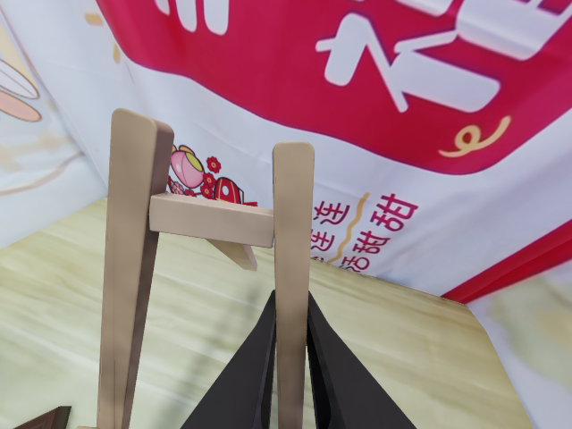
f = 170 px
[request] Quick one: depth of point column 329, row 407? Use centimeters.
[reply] I'd say 7.9 centimeters.
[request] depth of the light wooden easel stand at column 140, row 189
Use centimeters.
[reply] Estimated at 7.5 centimeters.
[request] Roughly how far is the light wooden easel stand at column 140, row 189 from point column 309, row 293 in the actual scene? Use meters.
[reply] I get 0.107 meters.
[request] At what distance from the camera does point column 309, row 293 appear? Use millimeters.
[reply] Point column 309, row 293 sits about 108 millimeters away.
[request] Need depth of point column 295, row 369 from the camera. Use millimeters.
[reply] Close to 107 millimeters.
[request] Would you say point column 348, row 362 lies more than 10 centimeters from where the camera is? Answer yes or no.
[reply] no
